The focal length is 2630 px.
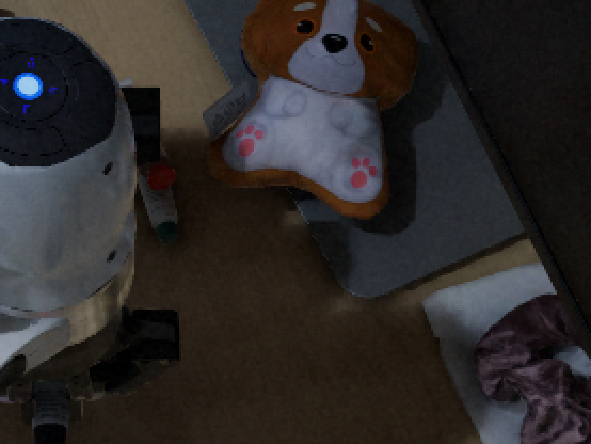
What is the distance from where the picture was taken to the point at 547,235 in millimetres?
1301

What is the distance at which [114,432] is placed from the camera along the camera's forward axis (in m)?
1.437

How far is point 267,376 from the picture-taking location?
4.778 feet

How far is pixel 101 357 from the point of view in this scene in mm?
1310

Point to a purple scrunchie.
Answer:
[579,432]

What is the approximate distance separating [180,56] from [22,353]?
0.391 metres

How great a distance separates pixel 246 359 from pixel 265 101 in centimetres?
14.4

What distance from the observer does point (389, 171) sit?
59.28 inches

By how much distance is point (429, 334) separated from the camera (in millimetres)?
1473

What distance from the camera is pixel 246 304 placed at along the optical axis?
147.4cm

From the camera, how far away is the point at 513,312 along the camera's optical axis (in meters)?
1.454

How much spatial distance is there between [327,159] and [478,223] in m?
0.106

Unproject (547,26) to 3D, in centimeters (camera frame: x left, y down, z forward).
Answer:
(-11.5, -8.9, 120.4)

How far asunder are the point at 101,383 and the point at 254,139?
17.8cm

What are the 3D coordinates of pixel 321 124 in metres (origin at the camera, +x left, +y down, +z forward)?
(-0.014, -0.053, 1.444)
